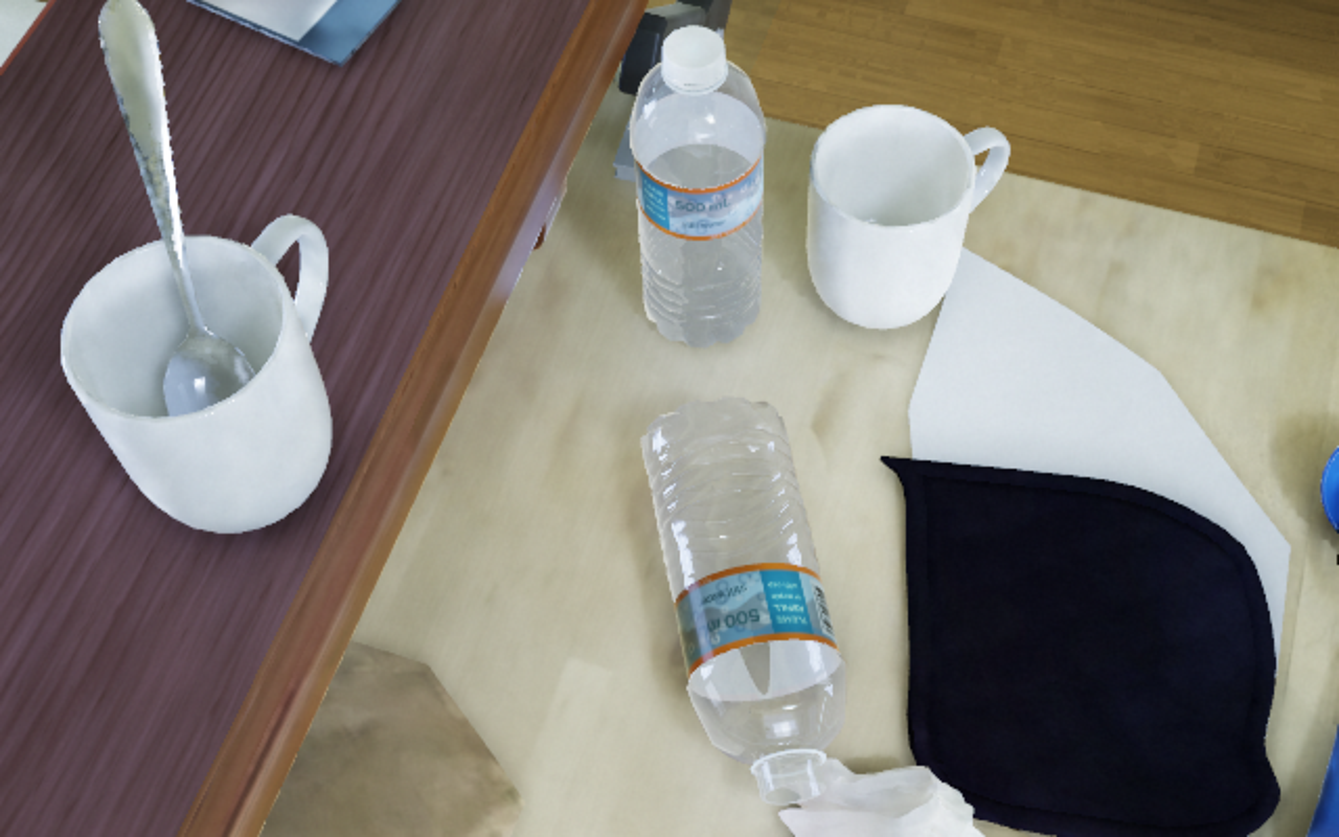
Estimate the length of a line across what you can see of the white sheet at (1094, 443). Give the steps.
Actual span ≈ 20.8 cm
Opposite edges: (929, 346), (1288, 557)
Span in pixels = sqrt((1288 - 929)^2 + (557 - 346)^2) = 416 px
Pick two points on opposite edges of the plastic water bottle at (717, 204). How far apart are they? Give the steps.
Actual span ≈ 6.2 cm
Opposite edges: (636, 204), (763, 204)
Span in pixels = 763 - 636 = 127 px
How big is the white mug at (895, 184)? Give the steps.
Actual span ≈ 11.4 cm
Opposite edges: (835, 313), (930, 113)
Span in pixels = sqrt((930 - 835)^2 + (313 - 113)^2) = 221 px
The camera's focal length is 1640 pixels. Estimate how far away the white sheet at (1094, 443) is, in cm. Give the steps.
Depth = focal length * actual span / span in pixels = 1640 * 20.8 / 416 = 82.0 cm
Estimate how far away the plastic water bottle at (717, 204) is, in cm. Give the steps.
Depth = focal length * actual span / span in pixels = 1640 * 6.2 / 127 = 80.1 cm
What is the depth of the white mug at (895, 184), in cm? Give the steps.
Depth = focal length * actual span / span in pixels = 1640 * 11.4 / 221 = 84.6 cm
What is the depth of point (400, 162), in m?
0.751
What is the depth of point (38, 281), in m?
0.722
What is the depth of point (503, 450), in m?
0.854
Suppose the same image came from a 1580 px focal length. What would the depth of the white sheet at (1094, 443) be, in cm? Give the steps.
Depth = focal length * actual span / span in pixels = 1580 * 20.8 / 416 = 79.0 cm
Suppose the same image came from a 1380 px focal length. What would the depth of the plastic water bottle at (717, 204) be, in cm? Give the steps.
Depth = focal length * actual span / span in pixels = 1380 * 6.2 / 127 = 67.4 cm
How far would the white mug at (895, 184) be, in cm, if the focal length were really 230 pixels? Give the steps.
Depth = focal length * actual span / span in pixels = 230 * 11.4 / 221 = 11.9 cm
